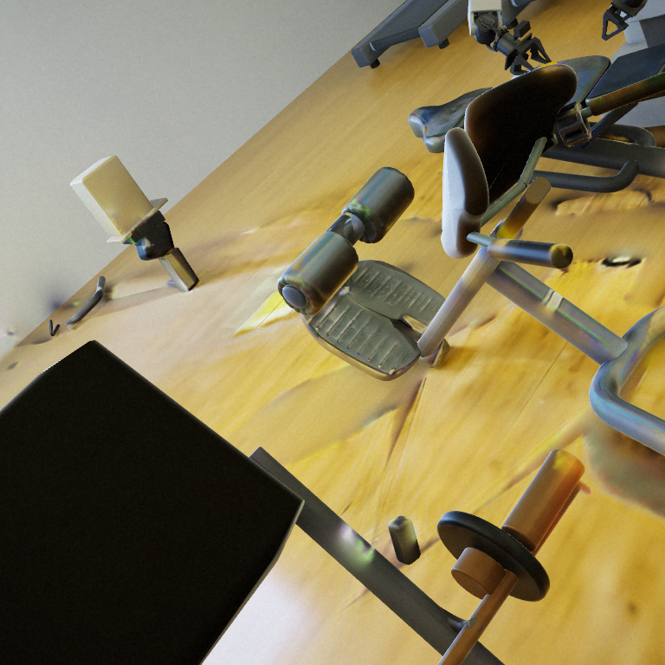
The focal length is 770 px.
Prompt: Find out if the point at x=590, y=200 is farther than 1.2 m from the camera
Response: Yes

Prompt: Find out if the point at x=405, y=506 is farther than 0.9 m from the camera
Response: Yes

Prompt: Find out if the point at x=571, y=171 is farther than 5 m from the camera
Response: No

